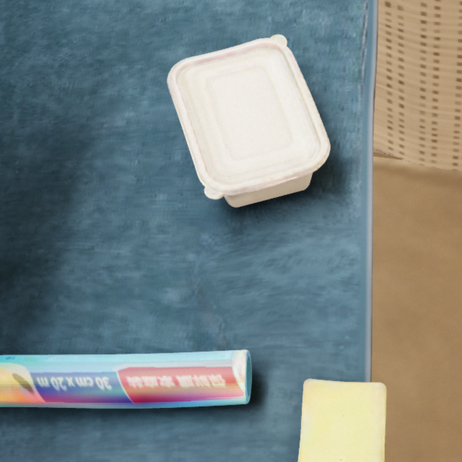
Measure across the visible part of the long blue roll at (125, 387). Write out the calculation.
True span ≈ 4.4 cm
Opposite edges: (125, 354), (126, 408)
Span in the image = √((126 − 125)² + (408 − 354)²) = 54 px
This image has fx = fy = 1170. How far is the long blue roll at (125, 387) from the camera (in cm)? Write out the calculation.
Depth = focal length × true span / span in the image = 1170 × 4.4 / 54 = 95.3 cm
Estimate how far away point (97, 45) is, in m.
1.262
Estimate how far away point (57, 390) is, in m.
0.956
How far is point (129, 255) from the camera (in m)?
1.084
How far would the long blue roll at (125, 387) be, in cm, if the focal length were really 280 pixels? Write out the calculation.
Depth = focal length × true span / span in the image = 280 × 4.4 / 54 = 22.8 cm
